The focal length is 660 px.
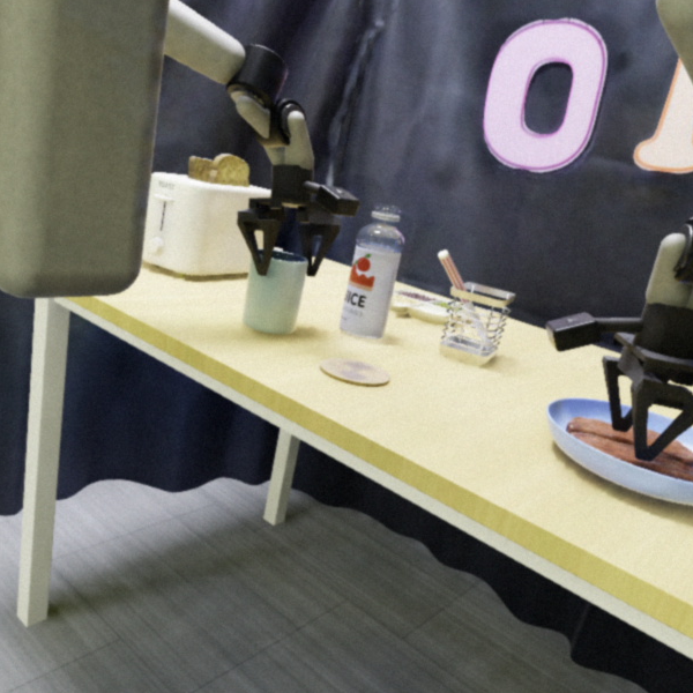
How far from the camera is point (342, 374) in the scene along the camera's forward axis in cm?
79.7

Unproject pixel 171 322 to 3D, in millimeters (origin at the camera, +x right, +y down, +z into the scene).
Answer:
(-235, -31, 878)

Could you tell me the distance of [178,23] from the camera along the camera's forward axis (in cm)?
76.7

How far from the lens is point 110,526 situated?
64.12 inches

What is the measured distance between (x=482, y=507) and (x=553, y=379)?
0.470m

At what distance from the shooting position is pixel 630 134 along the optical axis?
131.5cm

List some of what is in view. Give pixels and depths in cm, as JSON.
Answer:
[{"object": "juice bottle", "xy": [377, 291], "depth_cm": 97.7}, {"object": "wire container", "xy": [456, 350], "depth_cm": 98.5}, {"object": "round coaster", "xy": [358, 377], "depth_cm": 80.1}, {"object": "pale green cup", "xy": [274, 314], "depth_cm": 91.7}]

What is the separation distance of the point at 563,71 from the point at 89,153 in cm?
129.8

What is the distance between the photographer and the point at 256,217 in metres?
0.859

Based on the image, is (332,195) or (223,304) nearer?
(332,195)

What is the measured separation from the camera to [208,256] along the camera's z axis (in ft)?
3.780

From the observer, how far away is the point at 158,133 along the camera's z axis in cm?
149.0

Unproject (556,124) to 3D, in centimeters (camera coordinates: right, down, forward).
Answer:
(44.2, -47.0, 144.9)

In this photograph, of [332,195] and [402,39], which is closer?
[332,195]

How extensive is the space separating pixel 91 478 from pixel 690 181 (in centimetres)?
158.4

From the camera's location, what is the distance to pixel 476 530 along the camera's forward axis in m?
0.626

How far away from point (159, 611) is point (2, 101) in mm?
1276
